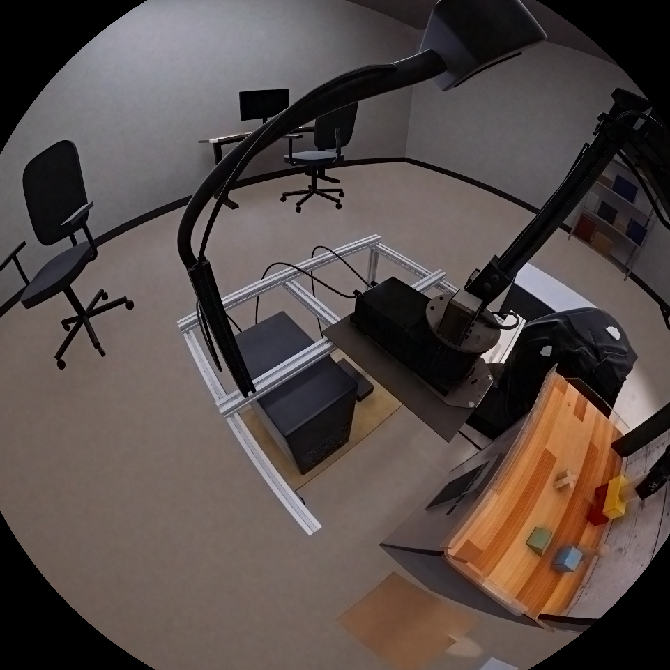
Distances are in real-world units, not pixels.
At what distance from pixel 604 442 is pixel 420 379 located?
40.6 centimetres

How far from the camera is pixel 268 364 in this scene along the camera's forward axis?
48.3cm

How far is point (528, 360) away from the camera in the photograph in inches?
21.20

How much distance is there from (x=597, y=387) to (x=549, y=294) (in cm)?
34.7

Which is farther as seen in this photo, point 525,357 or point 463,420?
point 525,357

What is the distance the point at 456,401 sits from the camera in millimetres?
332

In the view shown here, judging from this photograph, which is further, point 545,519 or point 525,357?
point 525,357

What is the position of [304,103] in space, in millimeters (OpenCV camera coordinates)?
(-13, -89, 75)

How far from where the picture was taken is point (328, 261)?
60.9 cm

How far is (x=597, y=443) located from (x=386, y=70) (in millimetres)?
580

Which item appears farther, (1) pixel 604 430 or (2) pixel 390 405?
(2) pixel 390 405

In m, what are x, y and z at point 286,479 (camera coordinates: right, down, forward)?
(-0.125, 0.369, 0.604)

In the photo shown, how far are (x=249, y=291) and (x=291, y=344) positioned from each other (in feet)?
0.447

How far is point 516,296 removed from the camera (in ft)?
2.058

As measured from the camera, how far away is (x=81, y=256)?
2.768 ft

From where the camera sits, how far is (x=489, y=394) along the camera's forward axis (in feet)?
2.404

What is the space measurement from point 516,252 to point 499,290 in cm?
4.6

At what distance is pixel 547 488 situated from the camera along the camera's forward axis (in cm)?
25.0

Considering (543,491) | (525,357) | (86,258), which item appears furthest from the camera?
(86,258)

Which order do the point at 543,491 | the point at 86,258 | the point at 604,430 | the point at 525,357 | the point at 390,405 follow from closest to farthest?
1. the point at 543,491
2. the point at 604,430
3. the point at 525,357
4. the point at 390,405
5. the point at 86,258

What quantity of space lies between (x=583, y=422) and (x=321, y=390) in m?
0.498

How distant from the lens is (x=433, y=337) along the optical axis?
1.022 ft

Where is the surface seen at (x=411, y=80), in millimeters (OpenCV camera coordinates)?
(29, -97, 65)
